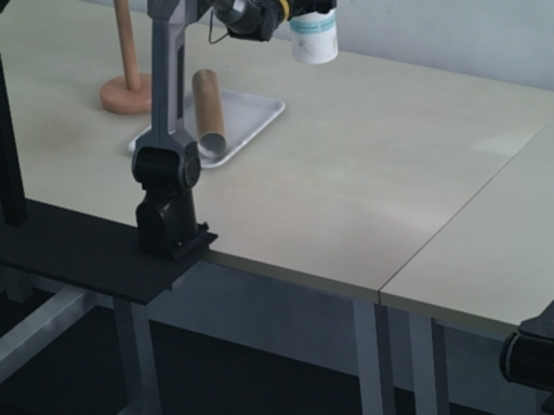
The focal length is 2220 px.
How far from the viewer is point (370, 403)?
11.800 ft

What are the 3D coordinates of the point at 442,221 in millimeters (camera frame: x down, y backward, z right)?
(22, -3590, 267)

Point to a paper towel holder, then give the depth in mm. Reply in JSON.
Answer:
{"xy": [123, 92], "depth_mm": 4045}

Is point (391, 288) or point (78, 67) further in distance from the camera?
point (78, 67)

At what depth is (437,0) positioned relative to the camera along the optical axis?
3.991m

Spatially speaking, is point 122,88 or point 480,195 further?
point 122,88

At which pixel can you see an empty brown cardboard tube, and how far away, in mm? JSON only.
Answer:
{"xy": [201, 81], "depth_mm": 3973}

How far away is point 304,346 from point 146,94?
0.806m

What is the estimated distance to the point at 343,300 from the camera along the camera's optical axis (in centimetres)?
447.3

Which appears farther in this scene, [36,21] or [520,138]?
[36,21]

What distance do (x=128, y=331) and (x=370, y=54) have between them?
0.817 metres

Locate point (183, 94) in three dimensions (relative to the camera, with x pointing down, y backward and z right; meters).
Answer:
(-0.176, -3.465, -0.146)

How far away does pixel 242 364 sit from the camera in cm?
462.9

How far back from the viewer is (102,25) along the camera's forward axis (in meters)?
4.361

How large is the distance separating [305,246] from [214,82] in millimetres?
532

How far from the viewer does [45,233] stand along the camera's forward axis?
361.8 cm

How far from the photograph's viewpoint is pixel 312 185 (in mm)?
3731

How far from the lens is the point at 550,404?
121.23 inches

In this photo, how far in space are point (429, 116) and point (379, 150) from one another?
0.145m
